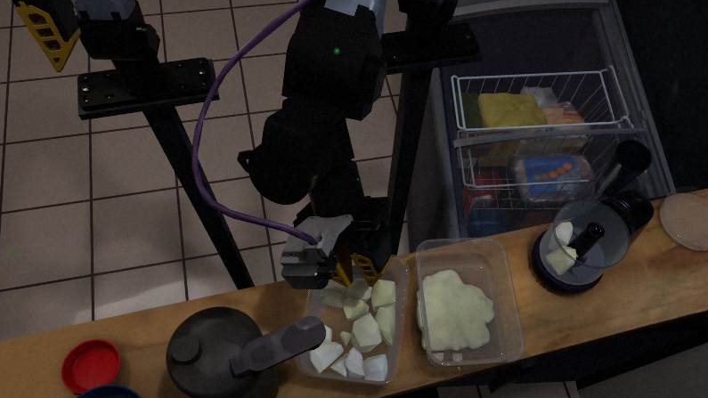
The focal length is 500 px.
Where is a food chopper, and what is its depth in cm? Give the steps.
Pixel: (634, 209)
Edges: (542, 282), (634, 190)
Apparent size = sqrt((634 - 542)**2 + (282 - 190)**2) = 130 px
Real size ~ 17.2 cm
Distance = focal length * real size / apparent size = 500 * 17.2 / 130 = 66.2 cm
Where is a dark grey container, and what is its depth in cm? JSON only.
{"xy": [246, 361], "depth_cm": 45.1}
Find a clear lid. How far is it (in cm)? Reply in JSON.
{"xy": [692, 209], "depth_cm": 80.2}
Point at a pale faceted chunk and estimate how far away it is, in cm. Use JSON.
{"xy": [365, 343], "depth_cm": 64.3}
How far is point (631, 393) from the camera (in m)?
1.472
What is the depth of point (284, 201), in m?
0.438
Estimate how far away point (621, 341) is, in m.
1.188
